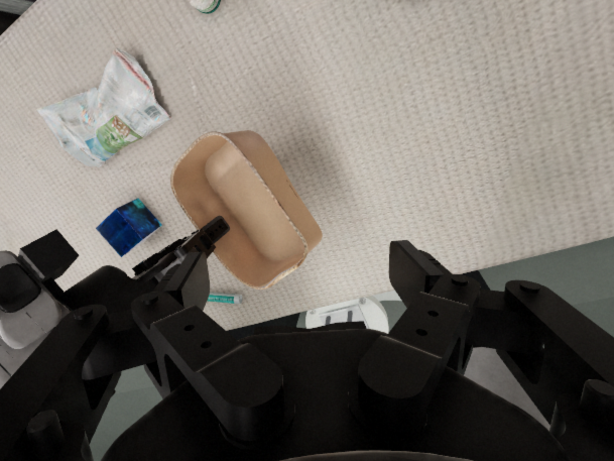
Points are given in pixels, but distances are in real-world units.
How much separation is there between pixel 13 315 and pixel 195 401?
0.223 meters

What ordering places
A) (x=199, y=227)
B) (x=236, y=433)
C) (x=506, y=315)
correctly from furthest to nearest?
1. (x=199, y=227)
2. (x=506, y=315)
3. (x=236, y=433)

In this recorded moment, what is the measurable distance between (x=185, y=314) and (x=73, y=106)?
52.2cm

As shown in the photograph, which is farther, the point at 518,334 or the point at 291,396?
the point at 518,334

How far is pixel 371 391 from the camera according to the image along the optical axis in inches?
2.34

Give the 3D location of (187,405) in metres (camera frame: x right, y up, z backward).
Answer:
(-0.025, -0.036, -0.066)

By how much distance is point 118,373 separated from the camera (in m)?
0.102

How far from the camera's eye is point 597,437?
2.67 inches

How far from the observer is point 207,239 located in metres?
0.319

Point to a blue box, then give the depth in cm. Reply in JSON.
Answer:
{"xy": [126, 235], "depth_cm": 49.1}

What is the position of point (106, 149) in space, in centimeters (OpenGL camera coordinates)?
(-31.7, 12.7, -47.4)

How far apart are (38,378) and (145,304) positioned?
1.26 inches

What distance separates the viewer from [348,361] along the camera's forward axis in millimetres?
77

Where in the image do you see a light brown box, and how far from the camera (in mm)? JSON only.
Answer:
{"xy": [270, 228], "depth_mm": 380}

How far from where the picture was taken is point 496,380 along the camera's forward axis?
48.2cm

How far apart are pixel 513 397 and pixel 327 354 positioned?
0.504 m

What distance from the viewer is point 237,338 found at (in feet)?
2.600

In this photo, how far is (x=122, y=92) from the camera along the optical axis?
42.6cm
